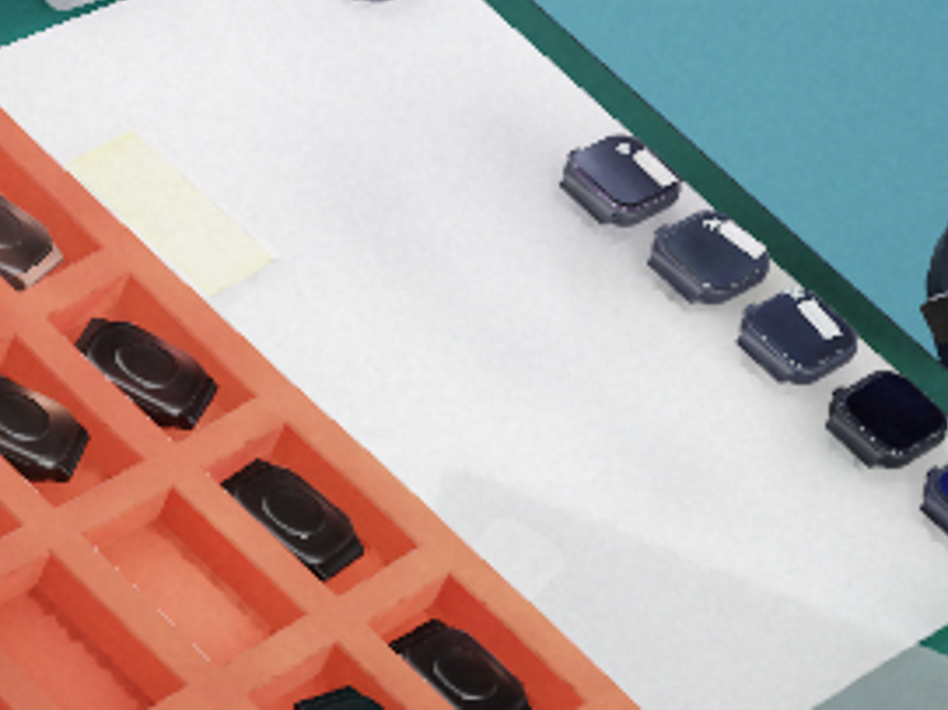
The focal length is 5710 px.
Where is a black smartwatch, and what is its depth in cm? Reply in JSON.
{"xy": [774, 337], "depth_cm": 236.9}
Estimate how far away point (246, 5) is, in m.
2.443
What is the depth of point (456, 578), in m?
2.126
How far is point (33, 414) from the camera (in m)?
2.125
